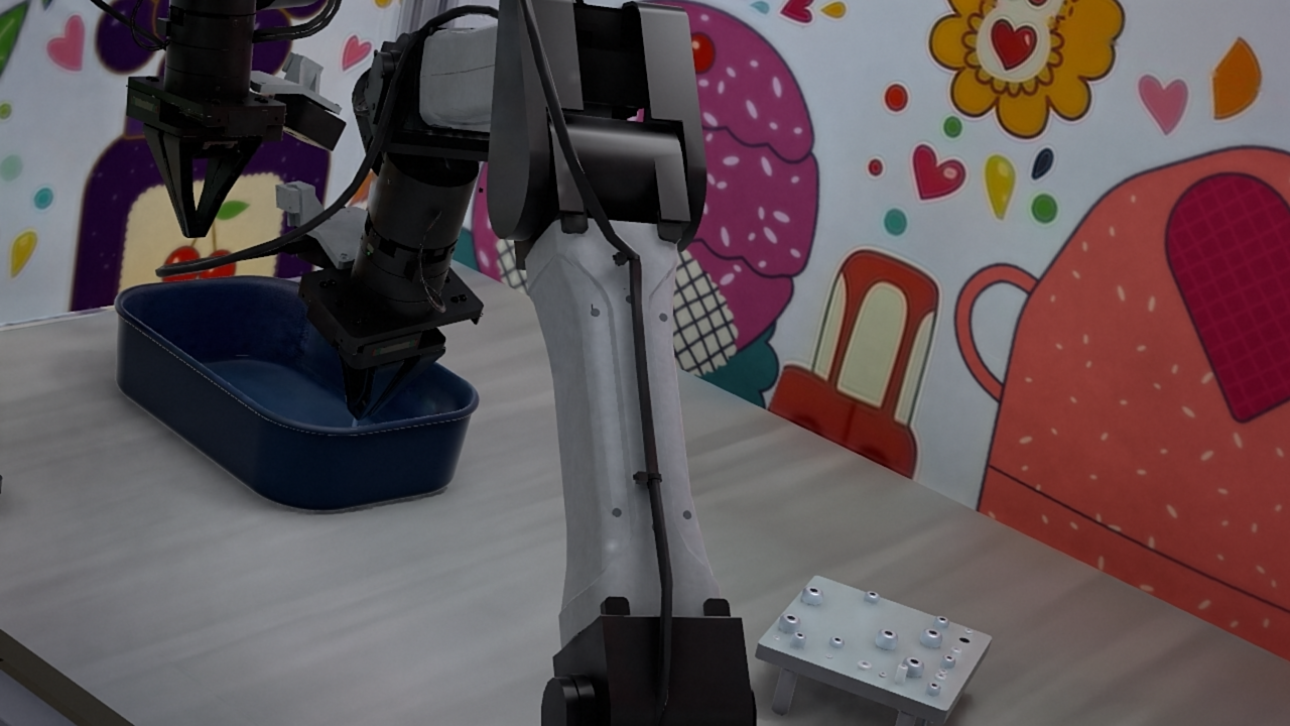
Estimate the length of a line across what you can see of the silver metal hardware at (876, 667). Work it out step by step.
Actual span ≈ 11.5 cm
Opposite edges: (764, 635), (962, 693)
Span in the image = √((962 - 764)² + (693 - 635)²) = 206 px
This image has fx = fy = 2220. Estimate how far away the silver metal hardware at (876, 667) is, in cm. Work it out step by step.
Distance = focal length × actual span / span in the image = 2220 × 11.5 / 206 = 123.9 cm
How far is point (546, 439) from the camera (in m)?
1.562
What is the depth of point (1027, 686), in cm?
135.2
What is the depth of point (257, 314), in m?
1.577
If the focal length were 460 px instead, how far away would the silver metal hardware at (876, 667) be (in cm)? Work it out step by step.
Distance = focal length × actual span / span in the image = 460 × 11.5 / 206 = 25.7 cm
